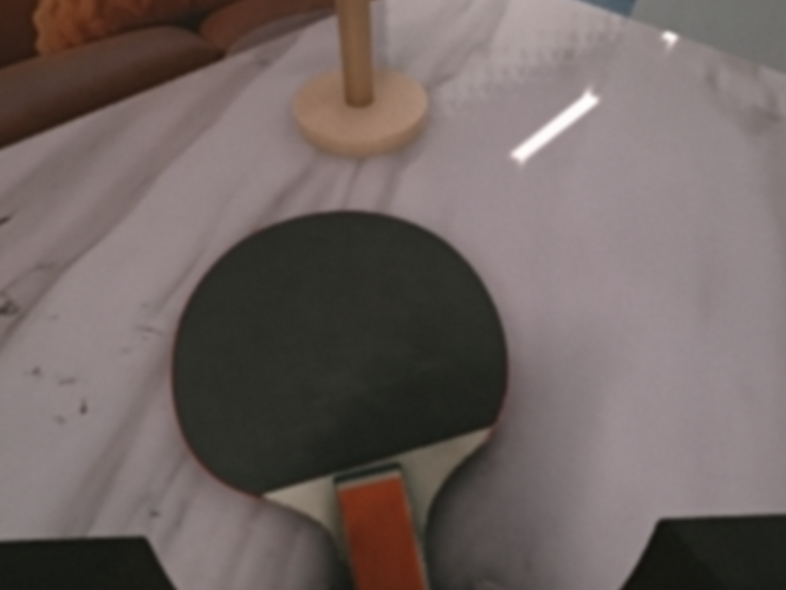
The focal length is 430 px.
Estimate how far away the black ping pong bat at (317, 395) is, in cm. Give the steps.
Real size ≈ 13.9 cm
Edges: (172, 346), (477, 449)
Size in the image = √((477 - 172)² + (449 - 346)²) = 322 px
Distance = focal length × real size / size in the image = 430 × 13.9 / 322 = 18.6 cm
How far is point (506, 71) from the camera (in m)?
0.34
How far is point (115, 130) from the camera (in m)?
0.30
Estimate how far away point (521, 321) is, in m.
0.21
